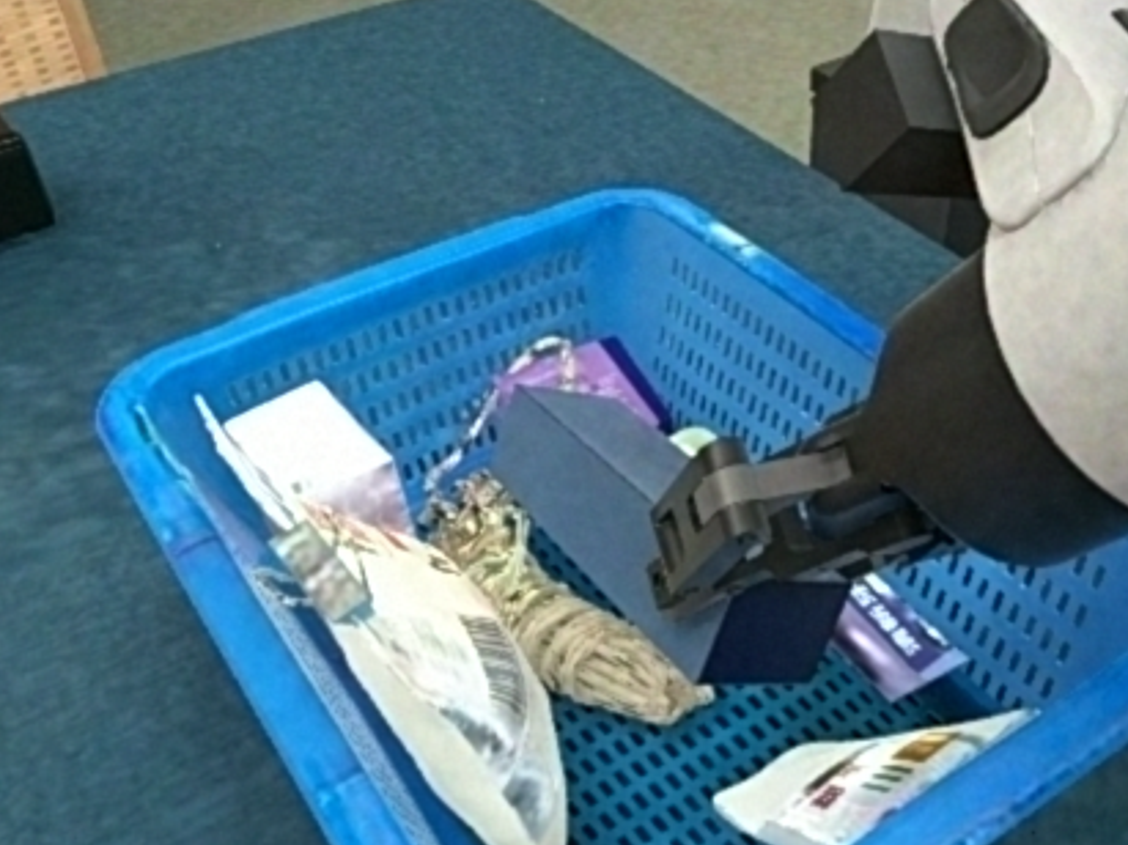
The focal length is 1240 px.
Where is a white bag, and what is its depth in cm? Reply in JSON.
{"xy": [470, 689], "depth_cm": 37.5}
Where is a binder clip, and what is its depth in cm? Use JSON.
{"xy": [316, 574], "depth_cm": 33.8}
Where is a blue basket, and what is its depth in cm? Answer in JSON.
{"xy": [177, 470], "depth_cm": 44.2}
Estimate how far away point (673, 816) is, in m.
0.448
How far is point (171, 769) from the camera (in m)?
0.473
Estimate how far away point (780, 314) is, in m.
0.512
